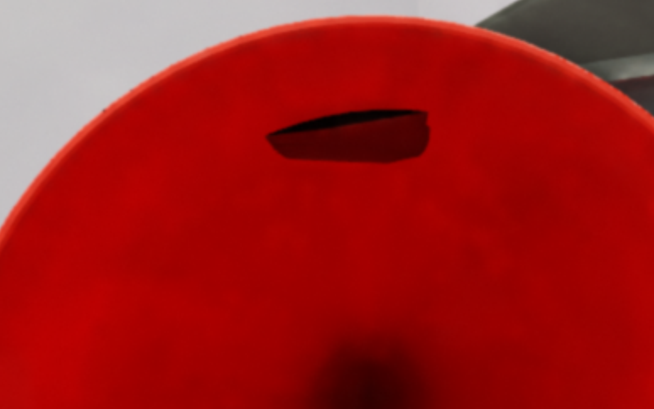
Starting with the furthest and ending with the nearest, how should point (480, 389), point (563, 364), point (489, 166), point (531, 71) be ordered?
point (480, 389), point (563, 364), point (489, 166), point (531, 71)

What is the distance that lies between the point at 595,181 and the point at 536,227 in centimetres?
3.3

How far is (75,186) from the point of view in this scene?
0.350ft

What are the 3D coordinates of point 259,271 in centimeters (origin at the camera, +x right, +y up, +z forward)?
(-1.2, -1.2, 17.6)

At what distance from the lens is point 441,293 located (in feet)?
0.603

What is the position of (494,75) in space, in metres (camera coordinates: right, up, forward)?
(0.018, 0.014, 0.109)

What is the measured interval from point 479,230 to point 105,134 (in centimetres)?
7.9

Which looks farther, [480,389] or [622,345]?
[480,389]

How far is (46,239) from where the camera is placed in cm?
10.8

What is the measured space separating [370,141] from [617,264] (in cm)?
3.7

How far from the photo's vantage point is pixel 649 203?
111mm

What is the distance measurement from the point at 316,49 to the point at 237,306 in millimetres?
79

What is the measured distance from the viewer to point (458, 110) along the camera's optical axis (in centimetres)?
12.3

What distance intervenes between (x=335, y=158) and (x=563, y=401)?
2.23 inches

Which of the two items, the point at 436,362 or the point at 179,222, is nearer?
the point at 179,222

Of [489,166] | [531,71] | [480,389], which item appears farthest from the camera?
[480,389]

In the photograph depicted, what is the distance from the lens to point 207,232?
15.6 cm

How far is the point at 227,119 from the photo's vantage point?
0.391 feet

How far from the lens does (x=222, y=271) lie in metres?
0.168

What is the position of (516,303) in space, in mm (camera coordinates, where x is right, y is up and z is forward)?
(32, -17, 171)

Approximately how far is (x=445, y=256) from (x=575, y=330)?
2.8 cm

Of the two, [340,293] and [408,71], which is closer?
[408,71]

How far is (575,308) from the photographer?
0.157 metres
